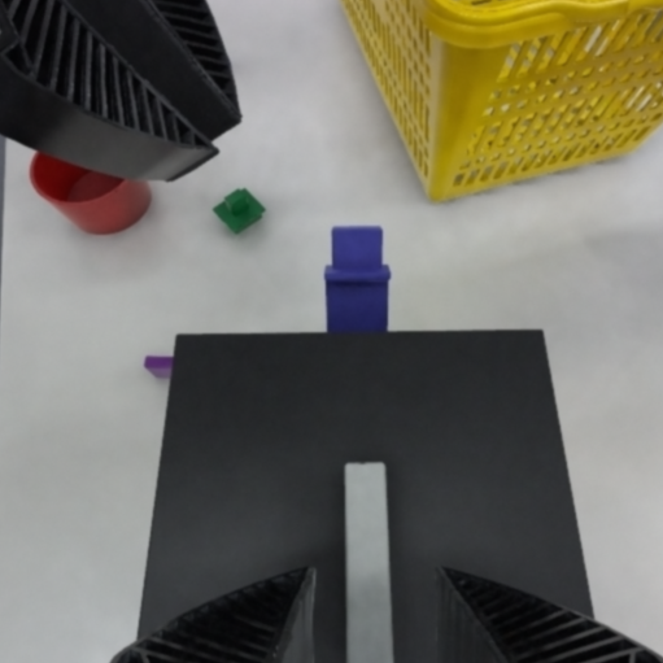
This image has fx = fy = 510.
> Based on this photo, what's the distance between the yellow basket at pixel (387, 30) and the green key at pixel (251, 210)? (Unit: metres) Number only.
0.167
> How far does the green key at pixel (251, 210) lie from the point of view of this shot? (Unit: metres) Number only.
0.405
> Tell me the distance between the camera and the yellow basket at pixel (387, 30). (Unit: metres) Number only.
0.377
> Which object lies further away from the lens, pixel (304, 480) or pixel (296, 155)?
pixel (296, 155)
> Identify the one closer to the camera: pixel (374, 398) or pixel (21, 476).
pixel (374, 398)
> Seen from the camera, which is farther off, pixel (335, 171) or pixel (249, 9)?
pixel (249, 9)
